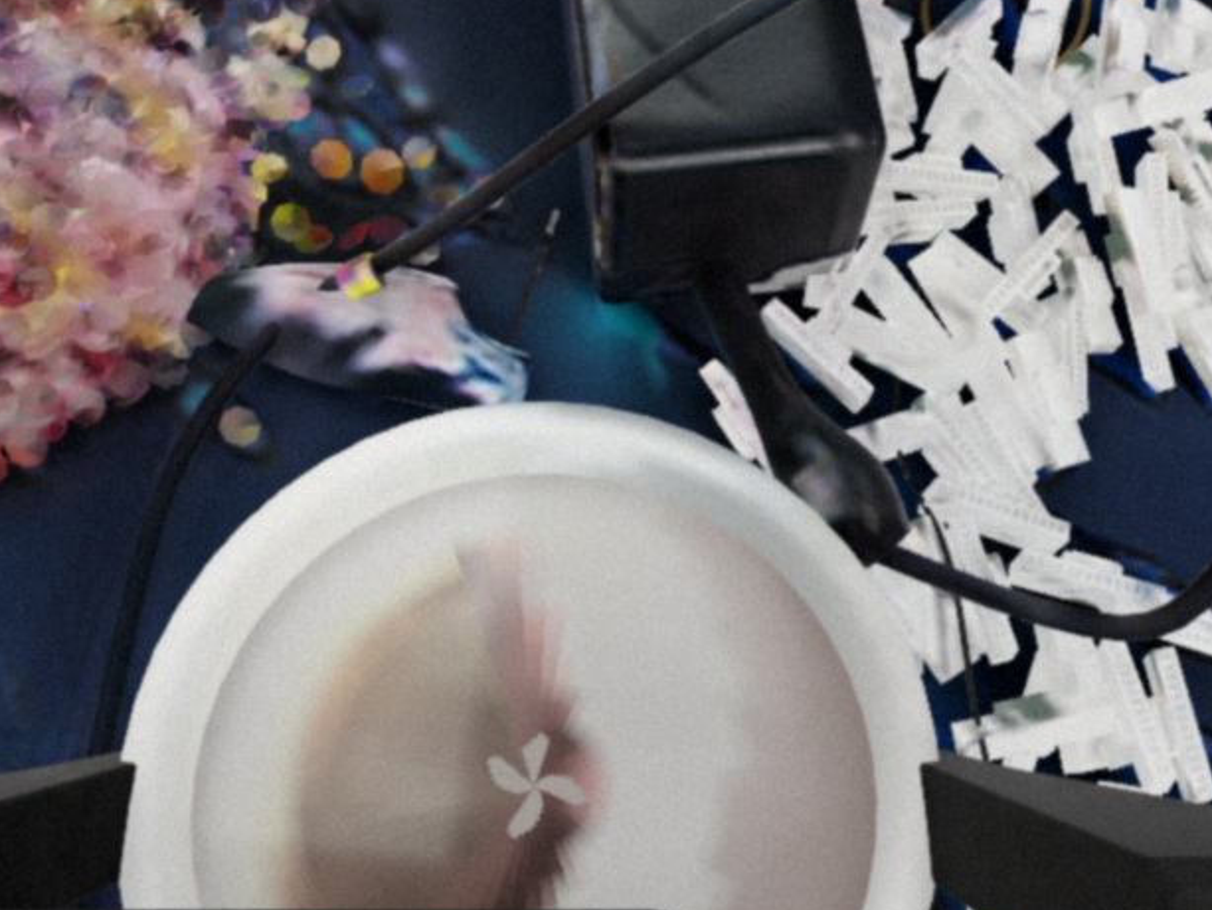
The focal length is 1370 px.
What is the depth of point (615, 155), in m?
0.259
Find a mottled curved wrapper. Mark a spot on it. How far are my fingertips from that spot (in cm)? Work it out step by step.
Where the fingertips would meet: pixel (546, 785), depth ~ 15.2 cm
Mottled curved wrapper: pixel (420, 313), depth ~ 28.7 cm
Ahead = object depth - fingertip depth = 28.7 - 15.2 = 13.5 cm
Right of the fingertips ~ -3.3 cm
Down from the fingertips ~ -7.0 cm
Total distance = sqrt(ahead**2 + right**2 + down**2) = sqrt(13.5**2 + (-3.3)**2 + (-7.0)**2) = 15.6 cm
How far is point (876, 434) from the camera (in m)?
0.285
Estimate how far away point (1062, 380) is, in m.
0.287
